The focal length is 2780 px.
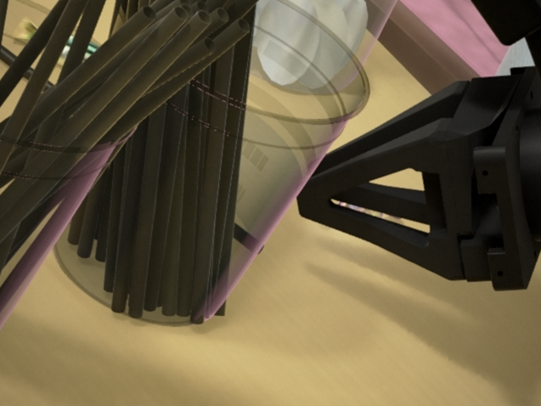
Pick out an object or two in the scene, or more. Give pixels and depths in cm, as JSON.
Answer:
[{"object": "black straw", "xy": [37, 84], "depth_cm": 95.2}]

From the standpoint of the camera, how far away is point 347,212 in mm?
1192

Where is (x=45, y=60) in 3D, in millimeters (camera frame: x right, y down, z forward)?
(-77, -48, 946)

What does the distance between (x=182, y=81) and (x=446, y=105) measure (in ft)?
0.806

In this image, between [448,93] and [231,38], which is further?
[448,93]

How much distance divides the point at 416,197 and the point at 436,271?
0.053m

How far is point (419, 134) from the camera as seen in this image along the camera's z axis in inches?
45.74

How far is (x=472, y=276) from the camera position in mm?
1167

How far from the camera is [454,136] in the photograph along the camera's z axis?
3.769 feet

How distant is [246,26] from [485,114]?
236mm

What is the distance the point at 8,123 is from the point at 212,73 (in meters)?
0.177

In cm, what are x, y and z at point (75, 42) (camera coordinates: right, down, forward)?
(-6.7, -5.5, 96.1)

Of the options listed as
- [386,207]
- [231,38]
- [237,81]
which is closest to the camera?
[231,38]

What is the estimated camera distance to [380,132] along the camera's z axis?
120.5 centimetres

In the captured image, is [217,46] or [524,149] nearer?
[217,46]

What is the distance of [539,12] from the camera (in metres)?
1.133

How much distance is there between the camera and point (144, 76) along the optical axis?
3.141ft

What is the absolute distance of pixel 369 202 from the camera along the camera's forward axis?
1219 mm
